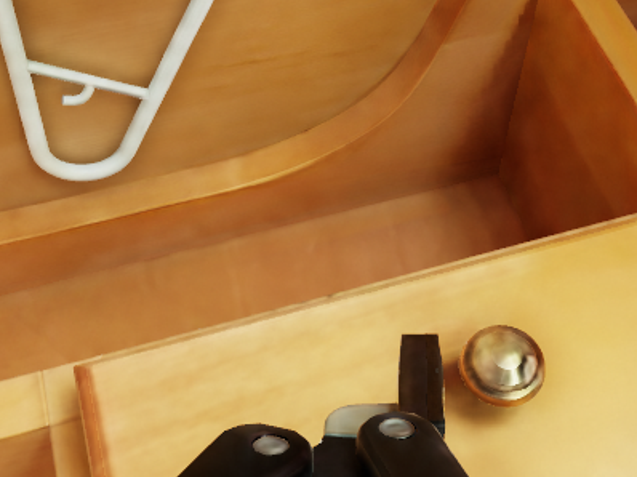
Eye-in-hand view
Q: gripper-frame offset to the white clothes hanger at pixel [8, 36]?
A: 0.167 metres left, then 0.060 metres up, then 0.163 metres forward
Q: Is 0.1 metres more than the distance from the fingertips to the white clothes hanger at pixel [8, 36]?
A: No
